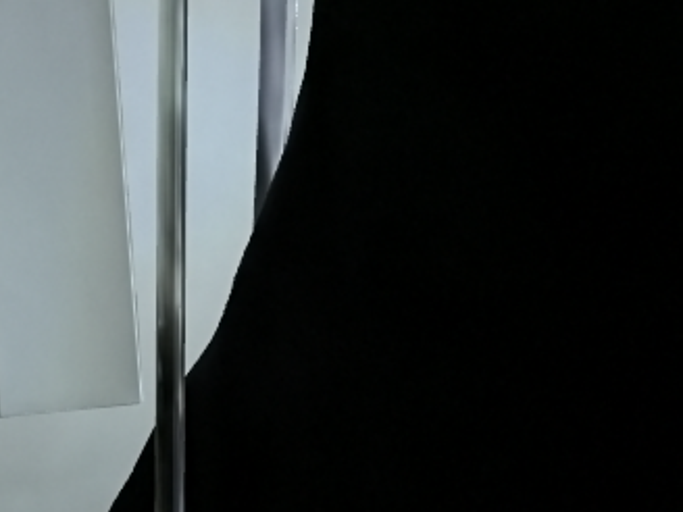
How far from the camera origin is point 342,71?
0.19 meters

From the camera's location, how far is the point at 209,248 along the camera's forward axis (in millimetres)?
497

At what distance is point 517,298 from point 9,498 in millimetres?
343

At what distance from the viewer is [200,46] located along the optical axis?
1.623ft

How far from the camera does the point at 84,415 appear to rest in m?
0.49

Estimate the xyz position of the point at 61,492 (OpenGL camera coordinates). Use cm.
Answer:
(-10.2, -8.6, -48.5)

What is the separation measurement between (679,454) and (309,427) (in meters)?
0.05

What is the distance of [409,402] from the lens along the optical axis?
18.6 cm

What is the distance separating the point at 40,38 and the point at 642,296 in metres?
0.08

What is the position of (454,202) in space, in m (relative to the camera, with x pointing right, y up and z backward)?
(0.015, 0.007, -0.180)

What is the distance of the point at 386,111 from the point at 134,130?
0.32 metres

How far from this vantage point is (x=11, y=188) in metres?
0.16

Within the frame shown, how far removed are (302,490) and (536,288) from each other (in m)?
0.05

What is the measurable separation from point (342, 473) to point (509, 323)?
0.110ft

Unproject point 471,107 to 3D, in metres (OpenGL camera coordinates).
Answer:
(0.017, 0.019, -0.178)

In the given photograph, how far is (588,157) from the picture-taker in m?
0.17

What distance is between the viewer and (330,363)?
0.19 metres

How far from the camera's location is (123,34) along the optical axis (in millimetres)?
487
